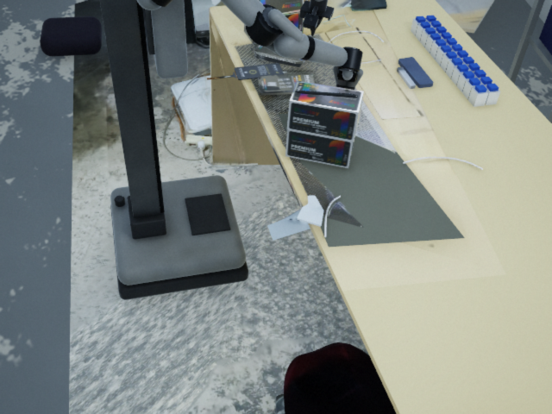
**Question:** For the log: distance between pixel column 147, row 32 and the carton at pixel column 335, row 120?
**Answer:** approx. 60 cm

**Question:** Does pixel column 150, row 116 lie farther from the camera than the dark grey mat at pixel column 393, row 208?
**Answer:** yes

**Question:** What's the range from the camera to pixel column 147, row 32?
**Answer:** approx. 191 cm

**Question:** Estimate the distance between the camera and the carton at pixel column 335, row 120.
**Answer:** approx. 181 cm

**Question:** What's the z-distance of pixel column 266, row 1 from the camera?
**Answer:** approx. 228 cm

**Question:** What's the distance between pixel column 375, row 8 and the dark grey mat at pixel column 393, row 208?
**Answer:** approx. 108 cm

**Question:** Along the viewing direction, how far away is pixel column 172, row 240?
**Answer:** approx. 249 cm

